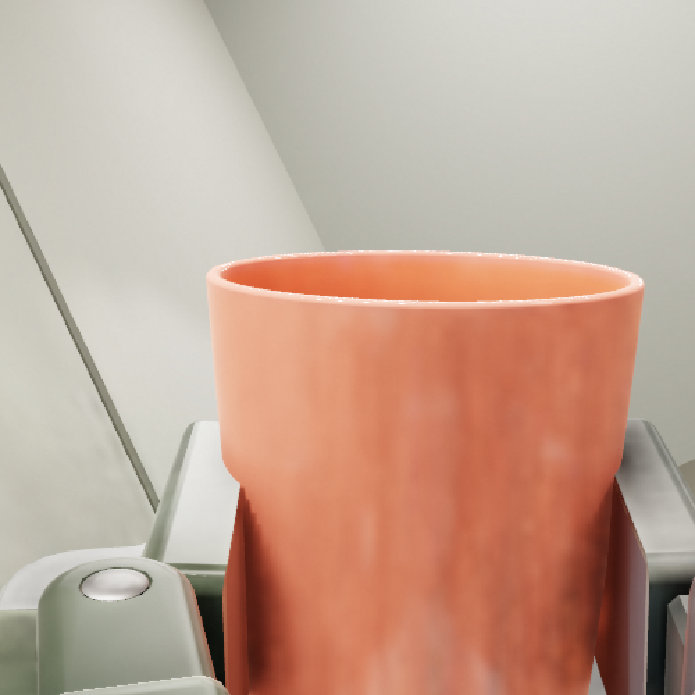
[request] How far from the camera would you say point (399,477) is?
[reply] 0.13 m
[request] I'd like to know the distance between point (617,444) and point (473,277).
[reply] 0.03 m
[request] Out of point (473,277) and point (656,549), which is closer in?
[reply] point (656,549)
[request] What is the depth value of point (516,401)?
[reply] 0.13 m
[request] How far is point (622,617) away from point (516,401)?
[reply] 0.02 m
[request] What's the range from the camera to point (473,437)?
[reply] 0.13 m
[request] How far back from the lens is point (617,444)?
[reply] 0.14 m
